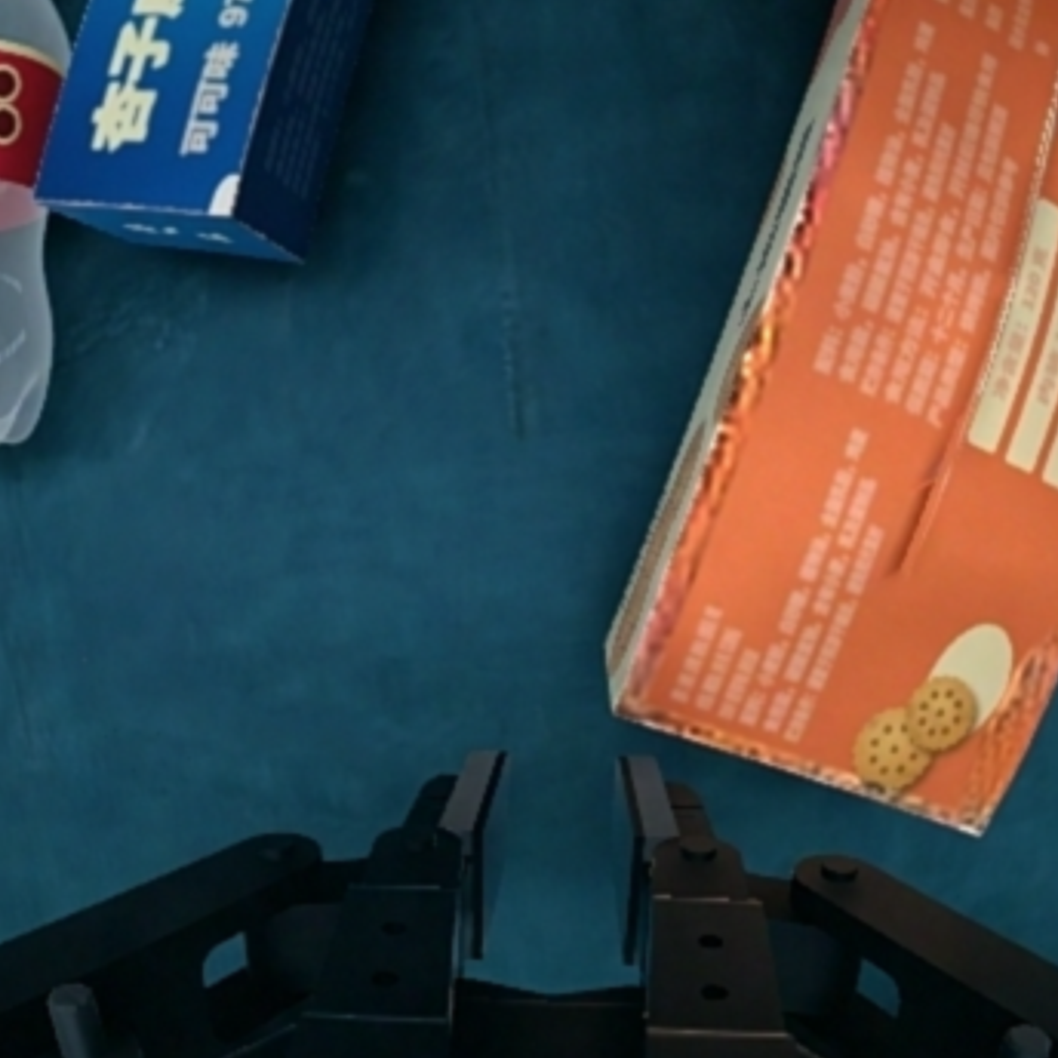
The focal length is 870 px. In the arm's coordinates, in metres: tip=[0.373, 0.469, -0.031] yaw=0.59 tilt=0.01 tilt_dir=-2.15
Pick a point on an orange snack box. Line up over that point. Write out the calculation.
Orange snack box: at (991, 38)
Going straight down, the gripper lands at: (567, 710)
Offset right in the image: about 0.083 m
Offset up in the image: about 0.154 m
Image right, in the arm's axes = (cos(yaw), sin(yaw)) = (cos(0.59), sin(0.59)) = (0.831, 0.556)
Image up, in the arm's axes = (-sin(yaw), cos(yaw)) = (-0.556, 0.831)
Move = offset right * image right + offset up * image up = 0.083 * (0.831, 0.556) + 0.154 * (-0.556, 0.831) = (-0.017, 0.174) m
Target = tip + move = (0.373, 0.469) + (-0.017, 0.174) = (0.356, 0.643) m
Distance to move = sqrt((-0.017)^2 + 0.174^2) = 0.175 m
Lined up already (within 0.02 m)? 0.175 >= 0.02, so no
